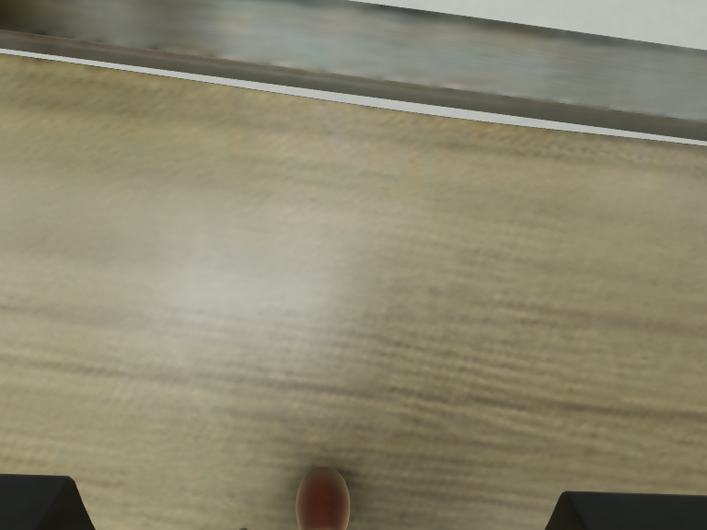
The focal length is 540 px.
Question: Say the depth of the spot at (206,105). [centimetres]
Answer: 21.2 cm

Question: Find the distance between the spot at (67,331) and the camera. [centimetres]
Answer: 20.2 cm

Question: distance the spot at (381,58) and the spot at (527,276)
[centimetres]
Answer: 10.4 cm

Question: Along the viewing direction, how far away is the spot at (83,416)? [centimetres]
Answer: 20.0 cm

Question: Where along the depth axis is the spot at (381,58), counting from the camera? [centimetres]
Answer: 21.8 cm

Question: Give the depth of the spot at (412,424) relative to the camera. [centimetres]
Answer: 20.7 cm

